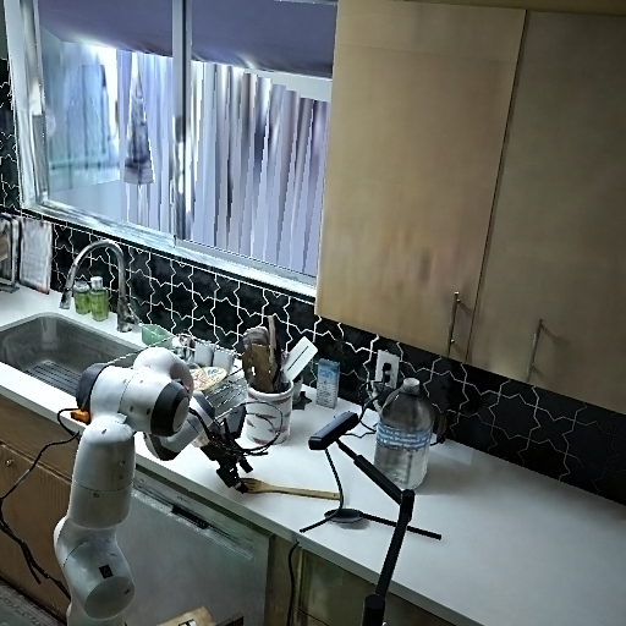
1. For this image, determine the depth of the large plastic water bottle at (x=397, y=459).
6.3 ft.
2. Depth reading at the slim carton at (x=324, y=366)?
7.5 ft.
3. From the camera, how far is the surface at (x=132, y=296)?
9.3 ft.
4. Which of the wall cupboard door at (x=426, y=198) or the wooden spatula at (x=261, y=367) is the shorter distance from the camera?
The wall cupboard door.
